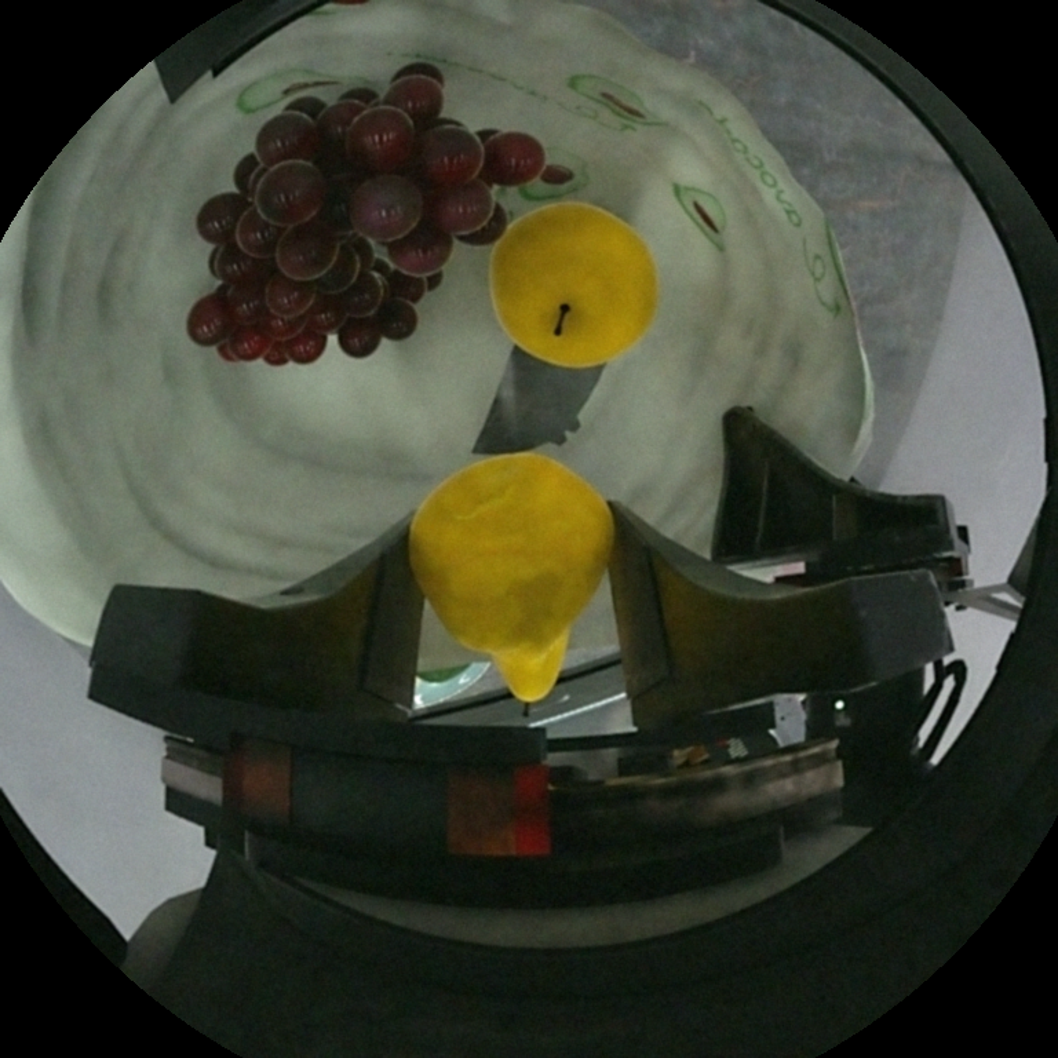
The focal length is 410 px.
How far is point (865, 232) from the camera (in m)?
0.211
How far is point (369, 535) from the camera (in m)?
0.218
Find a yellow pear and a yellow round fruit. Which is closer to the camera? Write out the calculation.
Yellow pear: at (500, 540), depth ≈ 10.6 cm
Yellow round fruit: at (609, 296), depth ≈ 13.9 cm
Compare the depths: 10.6 < 13.9
Answer: yellow pear
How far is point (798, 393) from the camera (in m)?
0.153
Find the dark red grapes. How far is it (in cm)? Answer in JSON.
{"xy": [420, 188], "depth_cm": 8.4}
